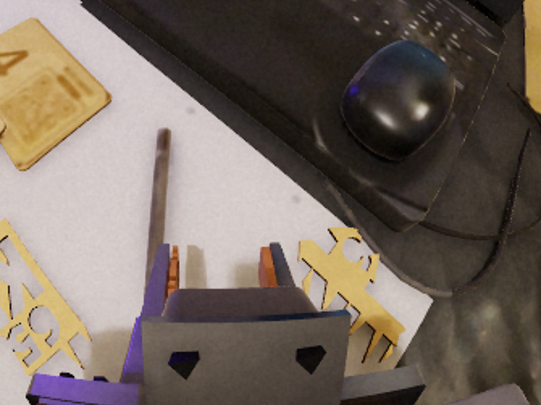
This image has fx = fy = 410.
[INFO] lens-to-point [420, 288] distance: 8.6 in
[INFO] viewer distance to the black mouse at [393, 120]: 7.8 in
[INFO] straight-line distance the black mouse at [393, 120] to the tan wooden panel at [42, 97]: 7.7 in
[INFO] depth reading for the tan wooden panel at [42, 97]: 8.1 in
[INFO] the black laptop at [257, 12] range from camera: 9.7 in
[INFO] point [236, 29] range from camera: 9.2 in
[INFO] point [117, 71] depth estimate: 8.9 in
